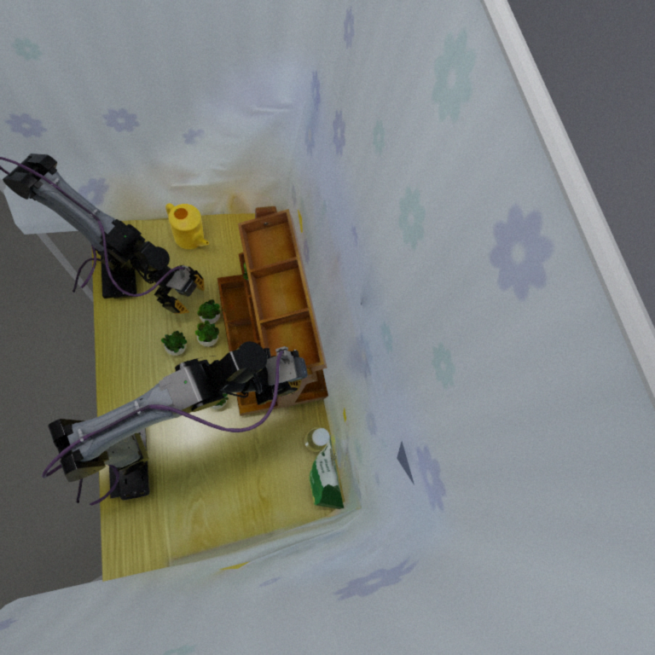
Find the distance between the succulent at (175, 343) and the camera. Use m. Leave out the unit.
1.256
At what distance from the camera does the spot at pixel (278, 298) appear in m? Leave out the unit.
1.057
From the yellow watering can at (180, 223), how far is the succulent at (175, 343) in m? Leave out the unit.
0.355
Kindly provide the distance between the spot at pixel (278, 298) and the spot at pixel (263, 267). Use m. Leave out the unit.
0.079
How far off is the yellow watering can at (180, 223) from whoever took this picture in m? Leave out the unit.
1.319
